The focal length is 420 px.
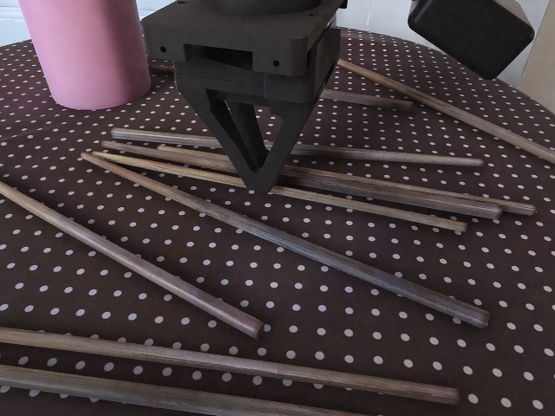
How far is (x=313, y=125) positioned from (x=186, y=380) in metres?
0.217

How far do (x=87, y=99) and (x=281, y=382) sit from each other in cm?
27.5

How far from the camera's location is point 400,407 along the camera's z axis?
15.9cm

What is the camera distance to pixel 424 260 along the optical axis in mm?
218

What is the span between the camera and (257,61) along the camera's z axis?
15.4cm

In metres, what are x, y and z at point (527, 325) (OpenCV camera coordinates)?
(0.113, 0.053, 0.190)

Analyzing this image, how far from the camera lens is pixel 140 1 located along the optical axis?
2.133 feet

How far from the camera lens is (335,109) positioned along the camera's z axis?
0.347m

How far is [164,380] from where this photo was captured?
166mm

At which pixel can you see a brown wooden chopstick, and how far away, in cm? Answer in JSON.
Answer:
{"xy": [312, 197], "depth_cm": 25.0}

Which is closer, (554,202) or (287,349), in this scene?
(287,349)

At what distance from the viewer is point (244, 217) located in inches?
9.17

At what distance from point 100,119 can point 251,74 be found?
0.646 ft

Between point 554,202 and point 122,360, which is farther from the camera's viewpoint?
point 554,202

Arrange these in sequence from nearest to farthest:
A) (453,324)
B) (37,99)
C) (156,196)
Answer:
(453,324)
(156,196)
(37,99)

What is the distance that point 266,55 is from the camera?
151 mm

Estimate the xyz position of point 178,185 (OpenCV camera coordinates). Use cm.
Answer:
(-6.2, -1.4, 26.5)

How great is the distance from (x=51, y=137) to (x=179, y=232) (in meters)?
0.149
